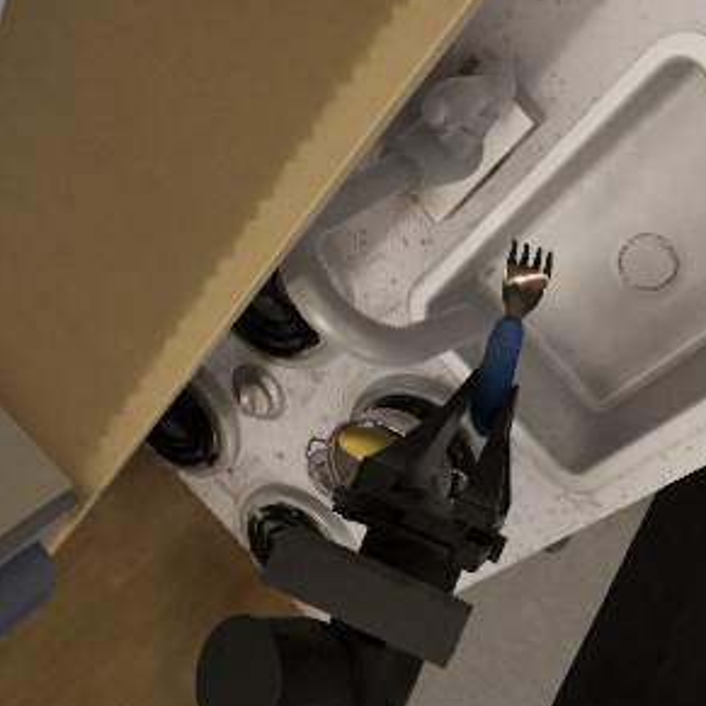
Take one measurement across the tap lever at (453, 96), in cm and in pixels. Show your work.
Real size ≈ 2.2 cm
Opposite edges: (439, 82), (473, 116)
Size in pixels = √((473 − 439)² + (116 − 82)²) = 48 px
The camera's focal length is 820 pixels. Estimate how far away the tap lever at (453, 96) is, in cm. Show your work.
Depth = focal length × real size / size in pixels = 820 × 2.2 / 48 = 37.6 cm
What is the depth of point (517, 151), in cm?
47.3
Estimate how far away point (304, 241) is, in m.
0.348
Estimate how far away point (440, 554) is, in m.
0.411
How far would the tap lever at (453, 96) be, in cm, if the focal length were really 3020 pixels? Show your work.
Depth = focal length × real size / size in pixels = 3020 × 2.2 / 48 = 138.4 cm
